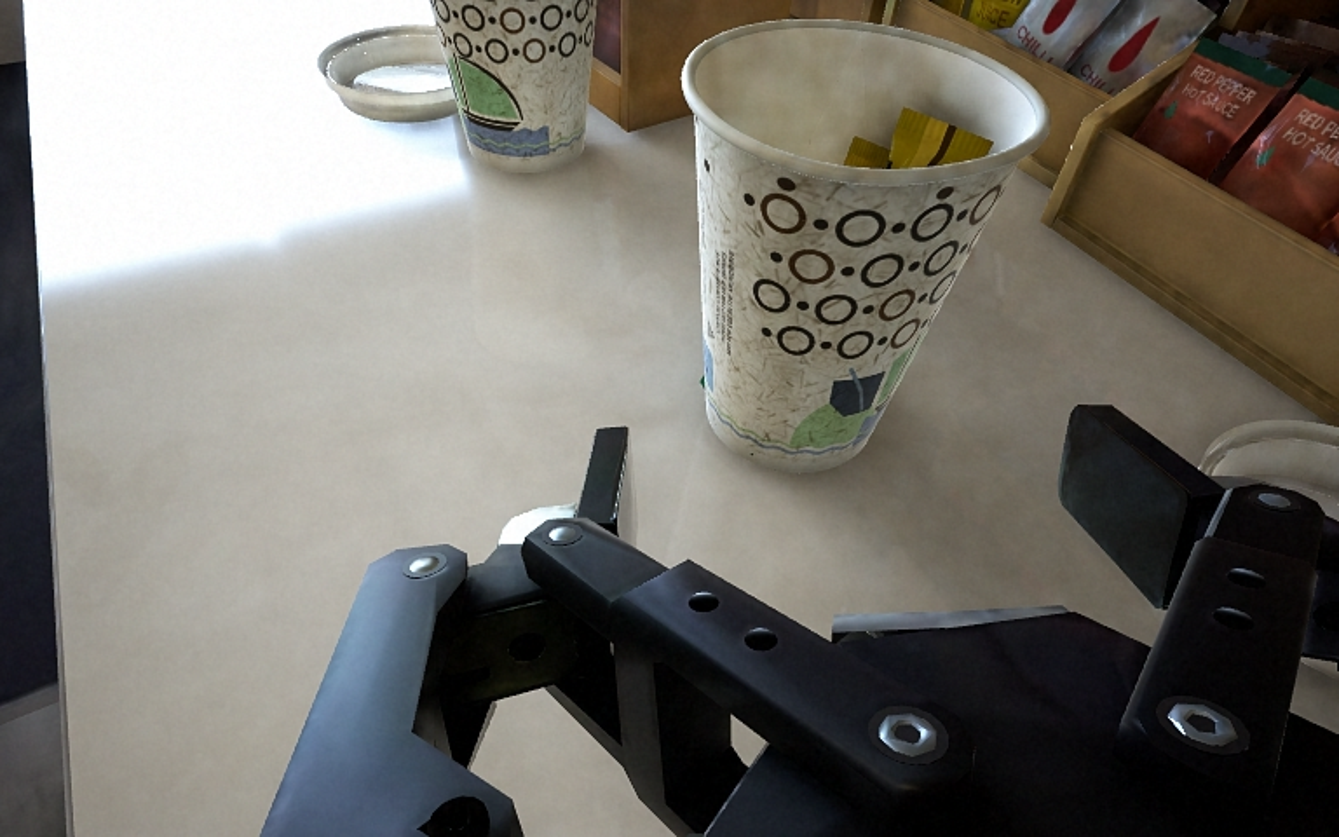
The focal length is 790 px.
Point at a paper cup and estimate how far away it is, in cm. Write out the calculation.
Pixel: (801, 382)
Endpoints: (704, 373), (907, 29)
Size in pixels = sqrt((907 - 704)^2 + (373 - 29)^2) = 399 px
Actual size ≈ 11.2 cm
Depth = focal length * actual size / size in pixels = 790 * 11.2 / 399 = 22.2 cm
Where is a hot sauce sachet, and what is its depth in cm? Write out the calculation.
Pixel: (1175, 126)
Endpoints: (1173, 80), (1246, 131)
Size in pixels = sqrt((1246 - 1173)^2 + (131 - 80)^2) = 89 px
Actual size ≈ 3.7 cm
Depth = focal length * actual size / size in pixels = 790 * 3.7 / 89 = 32.8 cm
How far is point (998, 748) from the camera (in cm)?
7.6
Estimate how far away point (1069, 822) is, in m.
0.069
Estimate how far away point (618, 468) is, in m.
0.135
